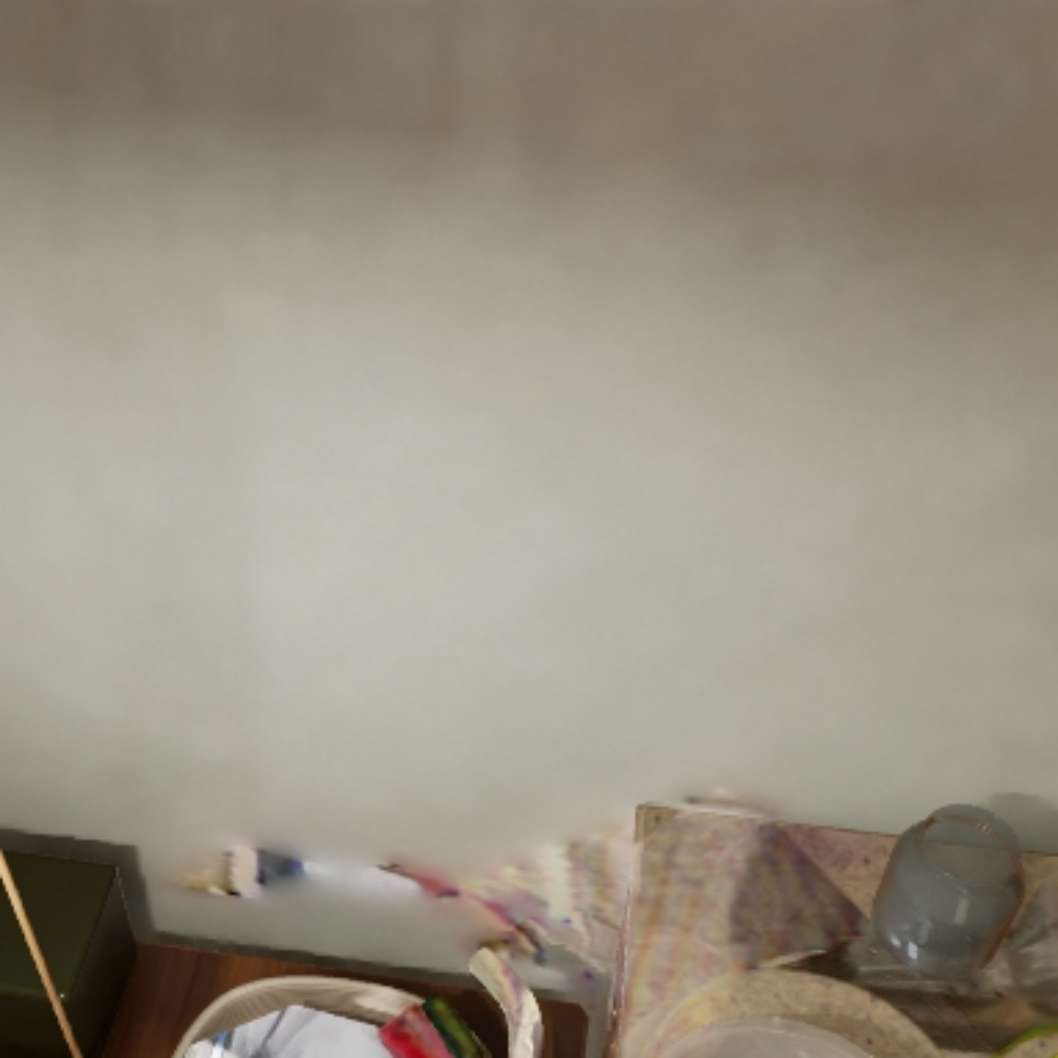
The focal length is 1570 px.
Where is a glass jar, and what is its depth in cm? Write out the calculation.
Pixel: (965, 915)
Edges: (911, 969), (989, 812)
Apparent size = √((989 − 911)² + (969 − 812)²) = 175 px
Real size ≈ 14.0 cm
Distance = focal length × real size ÷ apparent size = 1570 × 14.0 ÷ 175 = 125.6 cm
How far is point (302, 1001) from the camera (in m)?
1.358
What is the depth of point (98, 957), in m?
1.316
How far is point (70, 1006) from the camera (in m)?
1.262
